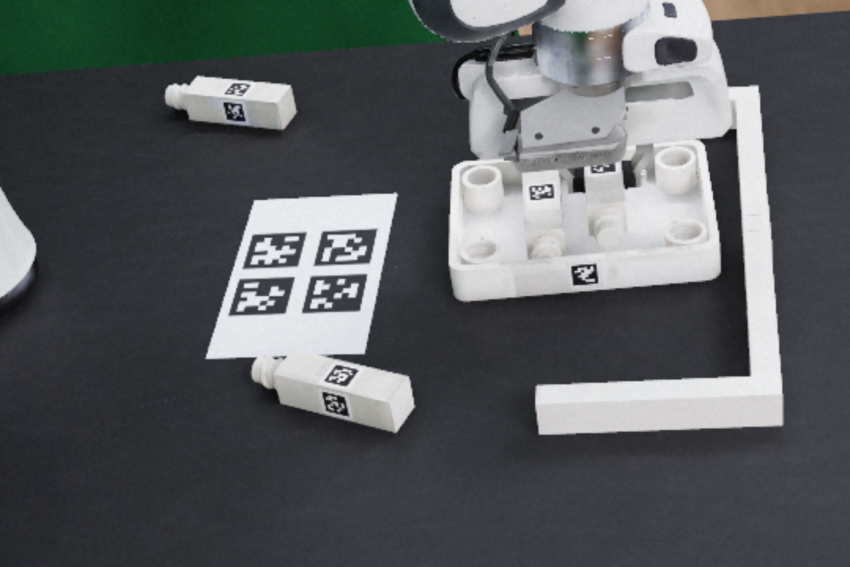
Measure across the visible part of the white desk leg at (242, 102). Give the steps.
Actual size ≈ 12.9 cm
Edge pixels: (165, 94), (295, 108)
Size in pixels = √((295 - 165)² + (108 - 94)²) = 131 px
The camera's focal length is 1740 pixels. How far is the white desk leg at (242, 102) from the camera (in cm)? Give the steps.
Distance = focal length · actual size / size in pixels = 1740 · 12.9 / 131 = 171.3 cm
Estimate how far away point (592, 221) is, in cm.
134.6
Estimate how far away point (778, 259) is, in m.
1.349
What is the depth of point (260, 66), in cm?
169.6
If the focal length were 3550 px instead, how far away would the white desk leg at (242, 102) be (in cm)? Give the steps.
Distance = focal length · actual size / size in pixels = 3550 · 12.9 / 131 = 349.6 cm
